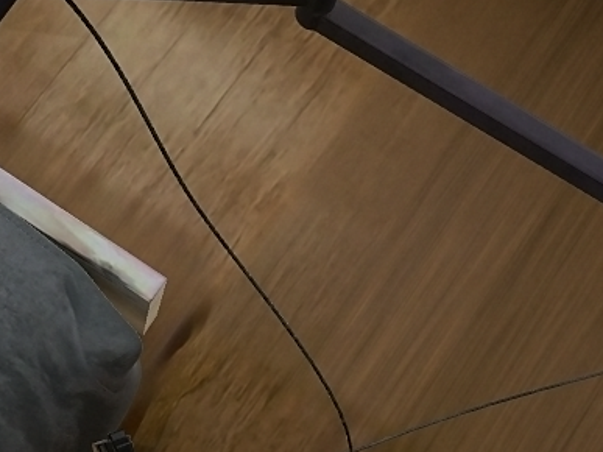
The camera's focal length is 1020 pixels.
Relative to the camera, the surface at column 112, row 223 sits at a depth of 1.93 meters.
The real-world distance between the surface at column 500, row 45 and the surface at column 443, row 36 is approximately 0.12 meters.
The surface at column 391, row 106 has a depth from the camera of 2.08 meters.
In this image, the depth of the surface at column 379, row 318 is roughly 1.98 meters.
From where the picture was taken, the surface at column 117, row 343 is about 1.43 meters away.
